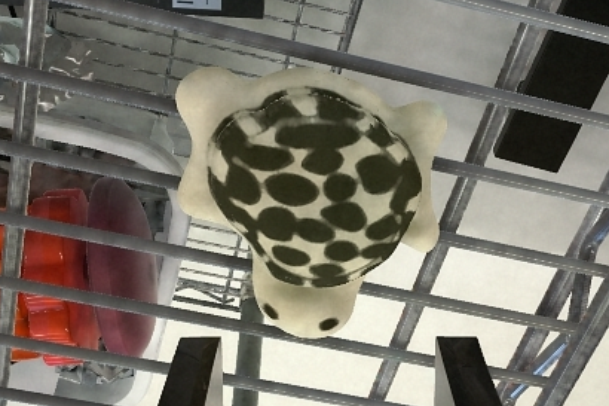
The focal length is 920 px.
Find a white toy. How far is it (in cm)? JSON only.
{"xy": [287, 177], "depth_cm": 18.3}
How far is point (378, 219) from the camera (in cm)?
18.8
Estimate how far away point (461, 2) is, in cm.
19.1
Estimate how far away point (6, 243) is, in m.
0.227
